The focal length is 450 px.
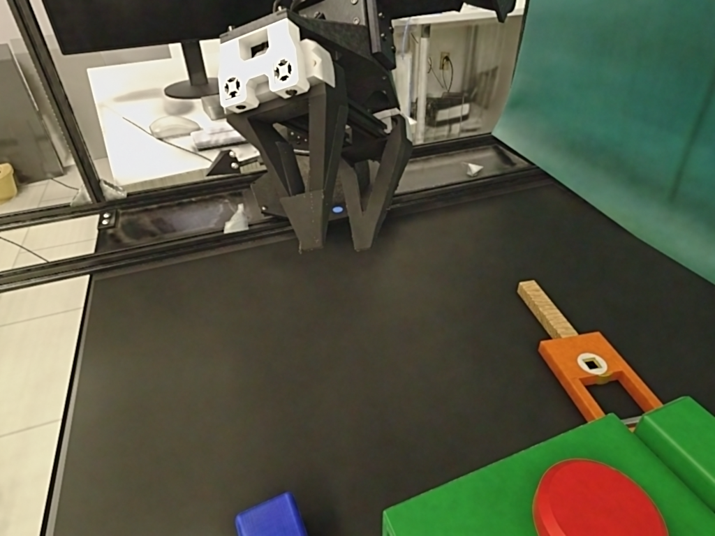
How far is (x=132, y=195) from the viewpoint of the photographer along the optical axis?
717 mm

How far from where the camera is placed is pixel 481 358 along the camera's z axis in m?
0.449

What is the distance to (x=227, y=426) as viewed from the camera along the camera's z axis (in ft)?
1.292

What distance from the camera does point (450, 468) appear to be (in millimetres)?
358

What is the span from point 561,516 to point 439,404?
0.856 ft

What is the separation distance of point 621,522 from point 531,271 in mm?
439

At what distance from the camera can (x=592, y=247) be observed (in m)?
0.599

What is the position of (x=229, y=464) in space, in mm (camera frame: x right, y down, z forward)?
(-103, 158, 366)

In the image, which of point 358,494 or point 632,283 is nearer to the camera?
point 358,494

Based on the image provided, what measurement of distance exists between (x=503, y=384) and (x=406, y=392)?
3.59 inches

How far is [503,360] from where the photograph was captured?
44.6 cm

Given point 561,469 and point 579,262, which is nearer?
point 561,469

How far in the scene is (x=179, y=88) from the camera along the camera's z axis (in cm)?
128.4

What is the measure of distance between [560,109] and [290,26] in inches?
25.53

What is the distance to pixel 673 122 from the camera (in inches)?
22.16

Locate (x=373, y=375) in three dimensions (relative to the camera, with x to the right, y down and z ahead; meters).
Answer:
(0.016, 0.103, 0.436)

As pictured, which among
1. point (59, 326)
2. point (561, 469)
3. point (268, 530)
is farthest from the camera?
point (59, 326)
